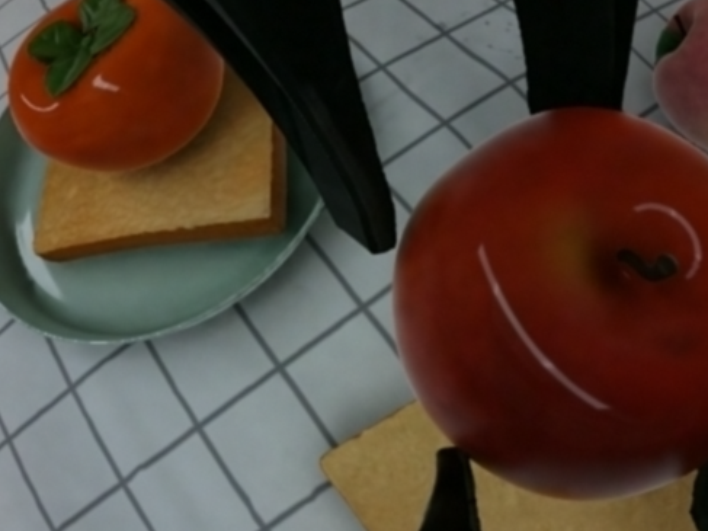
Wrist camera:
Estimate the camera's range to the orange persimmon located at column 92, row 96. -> 0.178 meters
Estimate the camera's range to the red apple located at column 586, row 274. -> 0.087 meters
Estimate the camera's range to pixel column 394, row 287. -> 0.112 meters
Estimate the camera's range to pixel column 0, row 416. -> 0.222 meters
